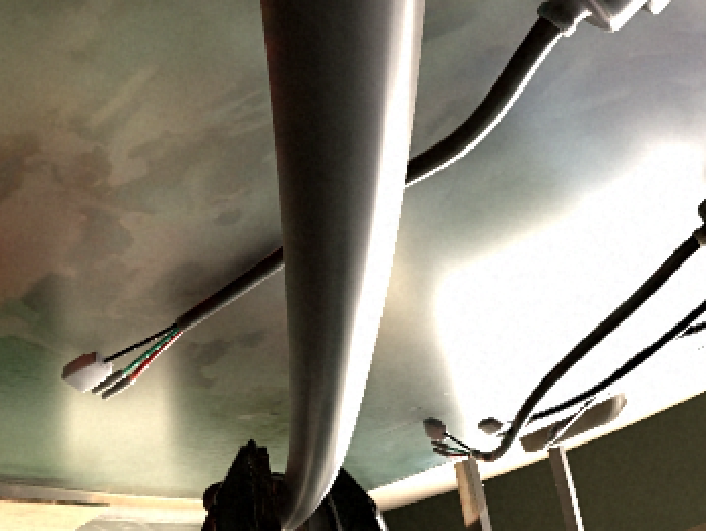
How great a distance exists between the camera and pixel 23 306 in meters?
0.21

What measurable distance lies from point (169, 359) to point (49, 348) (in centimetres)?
5.8

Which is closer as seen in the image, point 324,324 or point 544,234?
point 324,324

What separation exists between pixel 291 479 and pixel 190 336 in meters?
0.20

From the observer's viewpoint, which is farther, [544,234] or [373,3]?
[544,234]

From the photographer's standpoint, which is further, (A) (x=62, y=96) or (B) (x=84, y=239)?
(B) (x=84, y=239)

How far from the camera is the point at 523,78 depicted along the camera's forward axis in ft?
0.44

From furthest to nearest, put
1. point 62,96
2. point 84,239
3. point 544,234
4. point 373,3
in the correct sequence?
point 544,234, point 84,239, point 62,96, point 373,3

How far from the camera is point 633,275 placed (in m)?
0.29

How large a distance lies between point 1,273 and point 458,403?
323 millimetres

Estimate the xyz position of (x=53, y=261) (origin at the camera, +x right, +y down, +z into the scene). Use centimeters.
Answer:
(-10.3, -0.3, 18.7)

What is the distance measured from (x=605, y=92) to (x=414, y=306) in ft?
0.43

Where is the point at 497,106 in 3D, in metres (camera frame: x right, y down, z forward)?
(0.037, -0.039, 0.141)

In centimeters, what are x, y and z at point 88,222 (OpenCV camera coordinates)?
(-8.4, -1.5, 17.6)

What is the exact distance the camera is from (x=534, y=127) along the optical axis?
18.4cm

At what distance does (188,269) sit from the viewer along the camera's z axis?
0.690 feet

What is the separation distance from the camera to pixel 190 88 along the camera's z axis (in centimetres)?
14.3

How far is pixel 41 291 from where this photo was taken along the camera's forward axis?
0.20 m

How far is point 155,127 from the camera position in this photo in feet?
0.49

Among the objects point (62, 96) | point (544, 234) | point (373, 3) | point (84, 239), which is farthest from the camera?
point (544, 234)

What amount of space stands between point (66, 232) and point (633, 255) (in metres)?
0.25

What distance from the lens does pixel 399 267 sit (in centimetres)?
24.0
